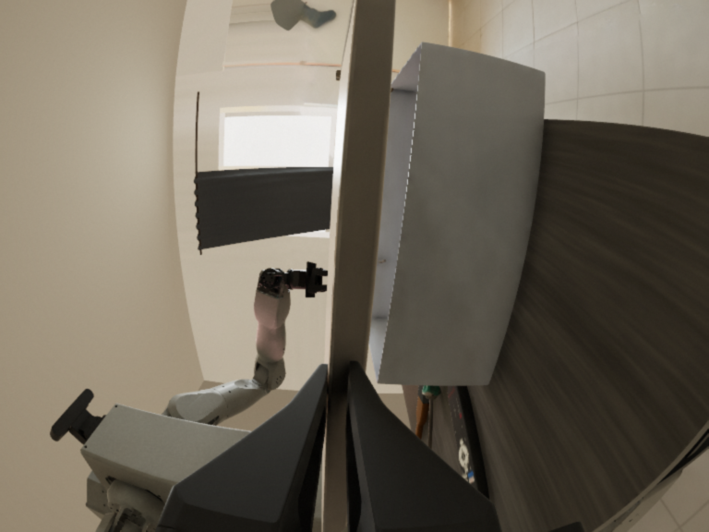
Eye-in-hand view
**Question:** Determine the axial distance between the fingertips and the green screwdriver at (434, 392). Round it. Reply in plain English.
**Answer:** The gripper's remaining advance to be level with the green screwdriver at (434, 392) is 23cm.

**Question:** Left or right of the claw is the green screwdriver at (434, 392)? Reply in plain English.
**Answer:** In the photo, the green screwdriver at (434, 392) is found to the right of the gripper.

